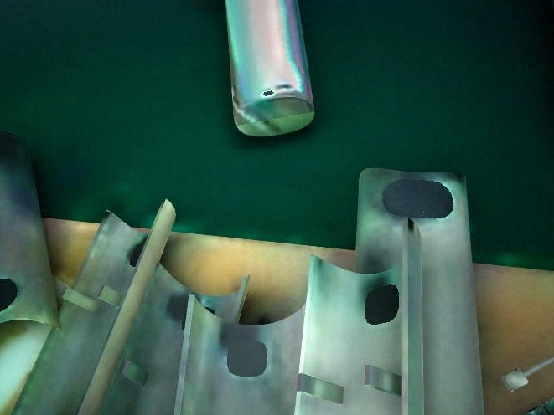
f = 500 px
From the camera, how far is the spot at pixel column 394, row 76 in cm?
22 cm.
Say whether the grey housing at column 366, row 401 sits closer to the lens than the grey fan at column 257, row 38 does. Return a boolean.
True
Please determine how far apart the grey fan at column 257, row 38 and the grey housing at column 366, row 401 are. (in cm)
15 cm.
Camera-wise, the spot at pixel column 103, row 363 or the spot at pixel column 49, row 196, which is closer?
The spot at pixel column 103, row 363.
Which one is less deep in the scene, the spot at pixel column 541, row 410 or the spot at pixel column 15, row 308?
The spot at pixel column 541, row 410.
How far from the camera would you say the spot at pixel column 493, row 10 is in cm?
23 cm.
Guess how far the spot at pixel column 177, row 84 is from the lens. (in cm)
25 cm.
